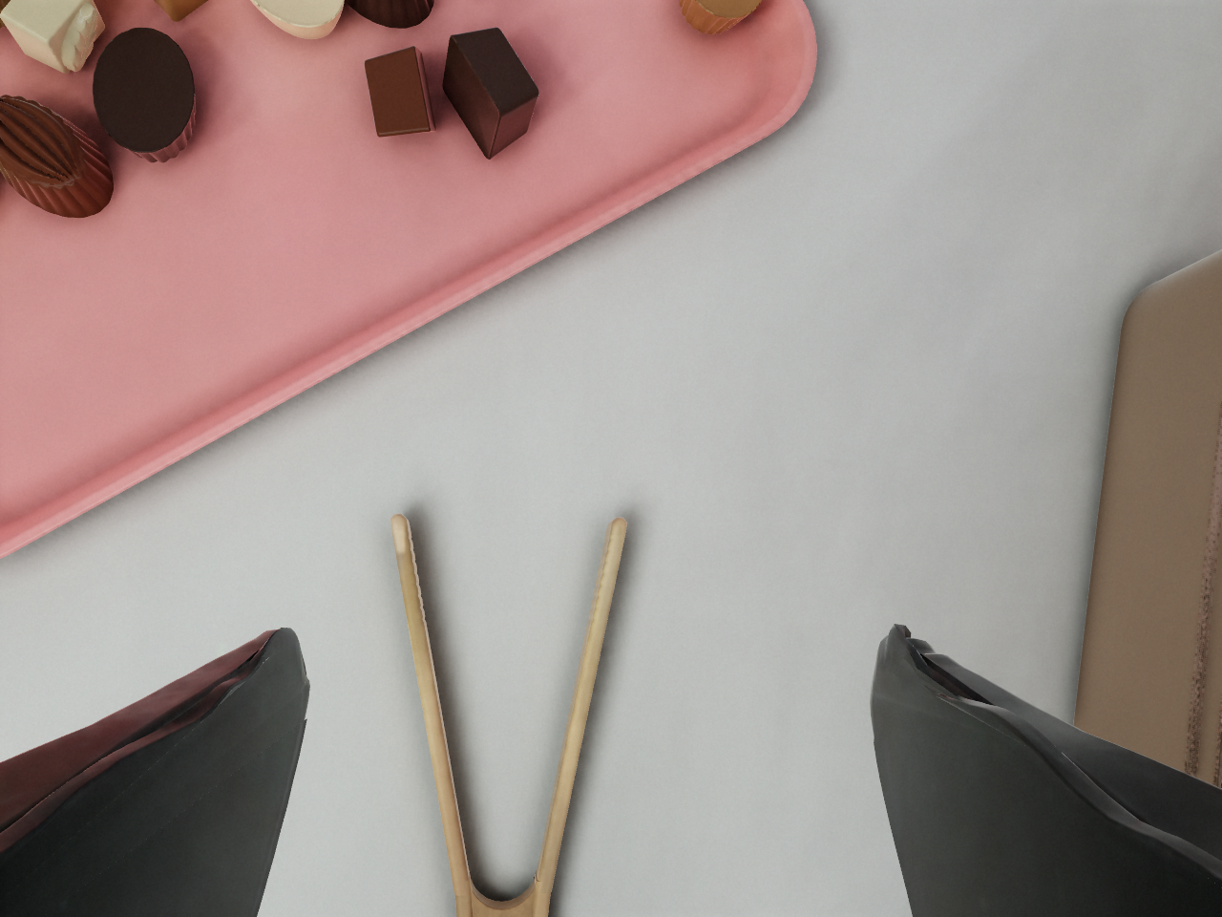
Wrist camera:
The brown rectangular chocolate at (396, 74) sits 11.5 inches from the camera.
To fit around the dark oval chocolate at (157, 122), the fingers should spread 1.0 inches.
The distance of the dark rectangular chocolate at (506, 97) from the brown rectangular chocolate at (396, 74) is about 1.3 inches.
